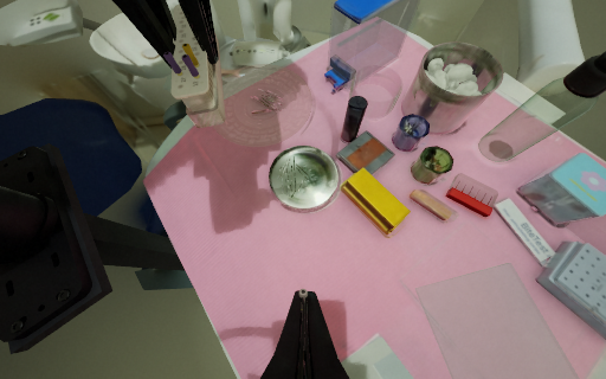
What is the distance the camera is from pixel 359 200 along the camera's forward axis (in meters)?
0.220

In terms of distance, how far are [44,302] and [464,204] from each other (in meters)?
0.398

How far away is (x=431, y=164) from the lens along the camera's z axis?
0.724ft

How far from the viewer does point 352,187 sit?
0.214 m

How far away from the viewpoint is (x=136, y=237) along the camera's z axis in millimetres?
344

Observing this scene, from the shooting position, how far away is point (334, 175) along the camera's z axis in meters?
0.239

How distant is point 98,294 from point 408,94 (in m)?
0.374

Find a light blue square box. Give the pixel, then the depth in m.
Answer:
(577,188), 0.189 m

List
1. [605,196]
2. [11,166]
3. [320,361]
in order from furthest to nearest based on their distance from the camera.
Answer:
[11,166], [605,196], [320,361]

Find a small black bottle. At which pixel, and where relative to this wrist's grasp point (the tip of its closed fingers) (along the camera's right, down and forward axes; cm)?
(350, 128), offset (5.1, -11.7, 13.3)

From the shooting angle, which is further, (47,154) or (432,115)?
(47,154)

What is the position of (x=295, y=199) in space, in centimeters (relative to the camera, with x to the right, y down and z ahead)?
(-0.8, 1.1, 23.1)

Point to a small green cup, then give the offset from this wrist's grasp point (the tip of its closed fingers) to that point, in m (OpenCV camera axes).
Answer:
(419,169), offset (0.117, -0.071, 0.121)

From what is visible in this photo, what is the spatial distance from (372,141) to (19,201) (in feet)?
1.132

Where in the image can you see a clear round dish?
(246,79)

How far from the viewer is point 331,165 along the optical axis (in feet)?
0.796

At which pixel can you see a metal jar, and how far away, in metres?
(445, 117), 0.230 metres

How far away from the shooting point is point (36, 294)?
0.640ft

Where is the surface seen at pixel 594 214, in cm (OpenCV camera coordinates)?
(24.1, 2.1, 18.1)

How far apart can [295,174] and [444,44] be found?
0.207 m

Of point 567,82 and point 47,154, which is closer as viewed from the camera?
point 567,82

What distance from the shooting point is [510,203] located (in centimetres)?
22.0
